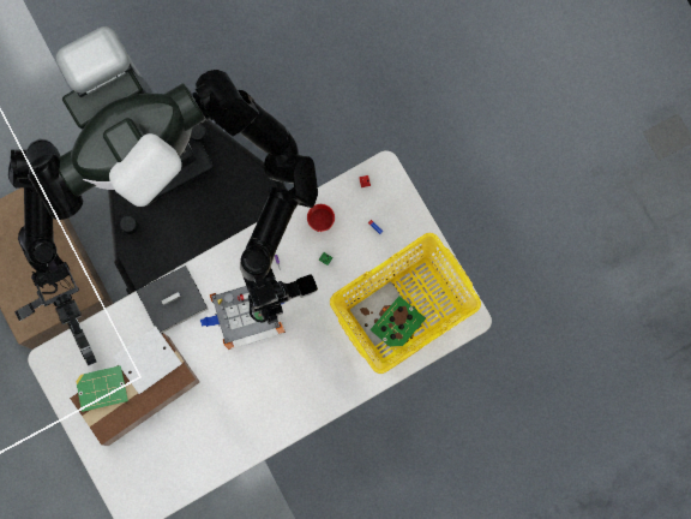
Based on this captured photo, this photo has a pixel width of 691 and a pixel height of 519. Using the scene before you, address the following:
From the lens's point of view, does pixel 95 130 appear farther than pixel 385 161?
No

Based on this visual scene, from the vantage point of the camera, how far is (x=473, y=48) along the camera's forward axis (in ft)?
17.444

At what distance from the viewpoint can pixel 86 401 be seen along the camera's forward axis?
4.376 m

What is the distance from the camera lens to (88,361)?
4306mm

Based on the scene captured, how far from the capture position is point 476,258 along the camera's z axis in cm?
522.0

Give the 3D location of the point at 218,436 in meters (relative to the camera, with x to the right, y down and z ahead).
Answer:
(-0.354, 0.495, 4.485)

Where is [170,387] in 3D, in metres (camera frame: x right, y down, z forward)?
(-0.477, 0.349, 4.386)

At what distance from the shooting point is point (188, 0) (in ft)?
17.575

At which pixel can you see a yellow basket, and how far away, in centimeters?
(385, 363), 444.8 centimeters

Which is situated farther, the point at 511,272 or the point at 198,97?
the point at 511,272

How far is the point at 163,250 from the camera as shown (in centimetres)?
495.1

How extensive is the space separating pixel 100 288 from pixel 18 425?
1.756 ft

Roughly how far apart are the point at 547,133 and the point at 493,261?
0.462 m

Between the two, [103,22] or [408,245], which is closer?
[408,245]

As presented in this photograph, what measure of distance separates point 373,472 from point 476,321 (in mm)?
845

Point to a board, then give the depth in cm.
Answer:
[408, 321], 450.7 cm

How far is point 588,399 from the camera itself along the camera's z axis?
5150mm

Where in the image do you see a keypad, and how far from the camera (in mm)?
(228, 296), 4388 mm

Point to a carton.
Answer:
(138, 405)

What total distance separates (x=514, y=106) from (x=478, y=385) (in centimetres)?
93.0

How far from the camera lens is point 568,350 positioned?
517.3 cm
